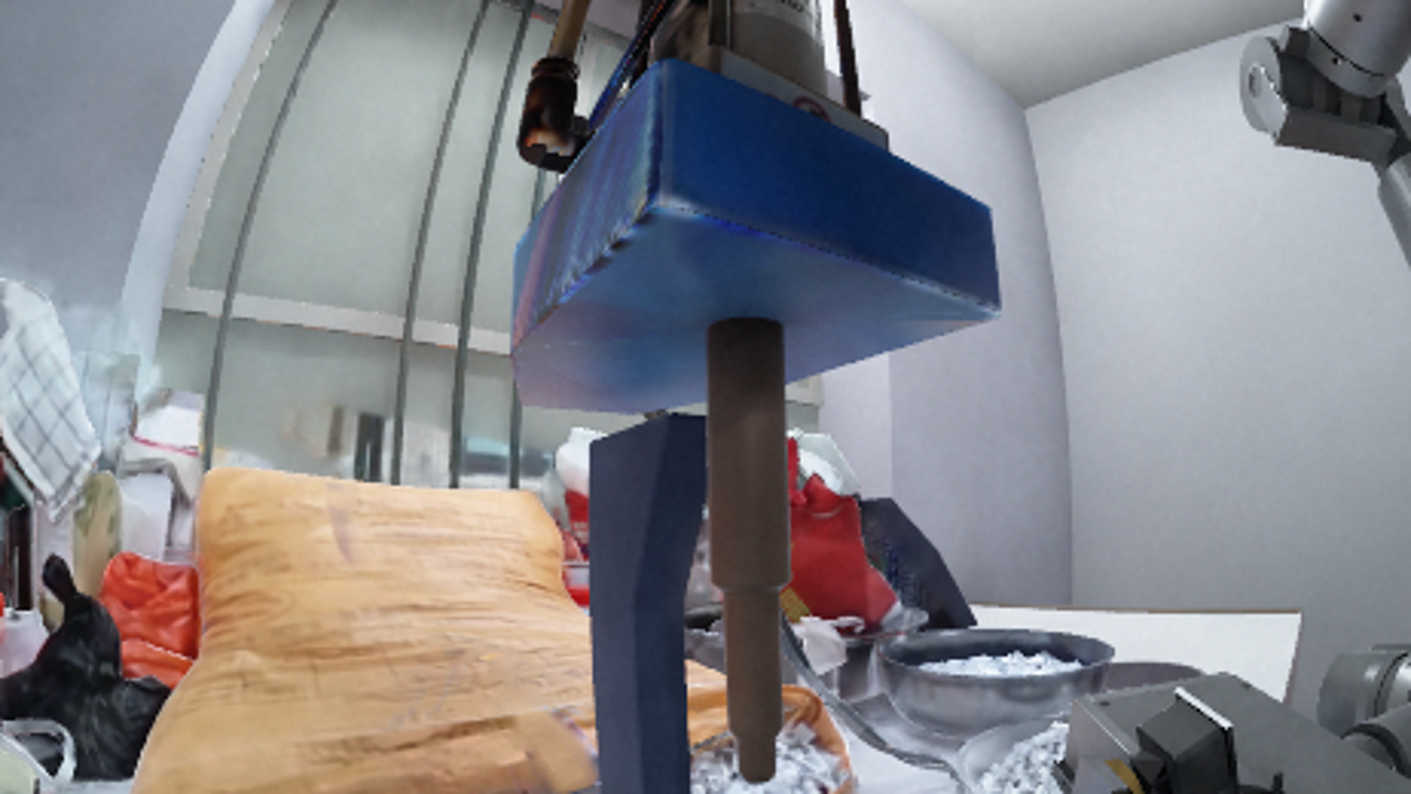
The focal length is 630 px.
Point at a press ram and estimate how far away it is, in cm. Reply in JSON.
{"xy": [755, 621], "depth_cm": 14.3}
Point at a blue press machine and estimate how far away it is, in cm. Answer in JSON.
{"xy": [841, 209], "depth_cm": 11.8}
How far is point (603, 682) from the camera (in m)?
0.232
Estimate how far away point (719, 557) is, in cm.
14.5
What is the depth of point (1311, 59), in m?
0.373
